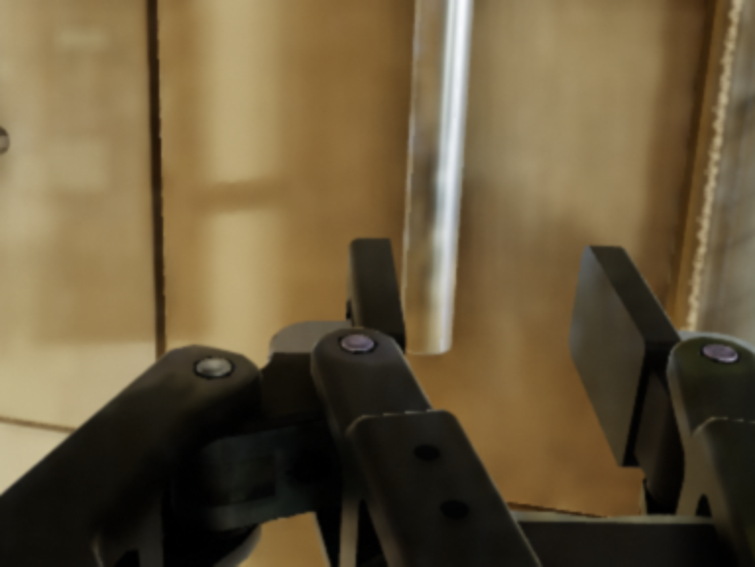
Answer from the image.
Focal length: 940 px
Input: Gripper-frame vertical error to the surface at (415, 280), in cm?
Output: 1.2 down
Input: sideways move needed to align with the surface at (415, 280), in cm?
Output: 0.9 left
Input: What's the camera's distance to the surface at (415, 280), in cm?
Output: 20.0
